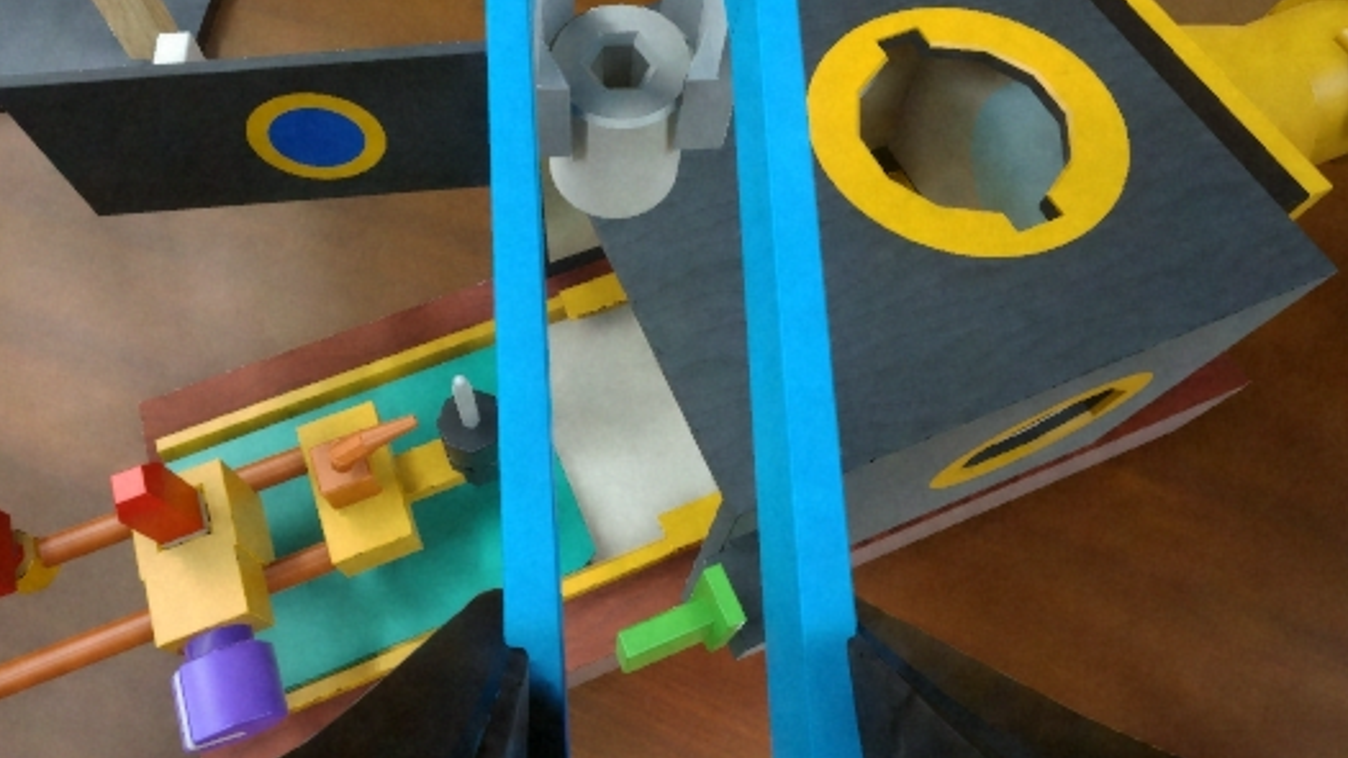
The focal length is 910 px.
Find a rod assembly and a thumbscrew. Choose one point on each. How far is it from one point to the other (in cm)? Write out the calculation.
Rod assembly: pixel (240, 584), depth ≈ 23.9 cm
Thumbscrew: pixel (224, 684), depth ≈ 22.7 cm
Offset across the image ≈ 2.1 cm
Depth offset = 23.9 - 22.7 = 1.2 cm
Straight-line distance = √(offset across the image² + depth offset²) = √(2.1² + 1.2²) = 2.4 cm
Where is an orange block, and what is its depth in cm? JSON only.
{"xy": [350, 471], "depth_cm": 25.4}
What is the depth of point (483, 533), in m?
0.297
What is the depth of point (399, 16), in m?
0.480
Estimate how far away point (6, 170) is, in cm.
43.9
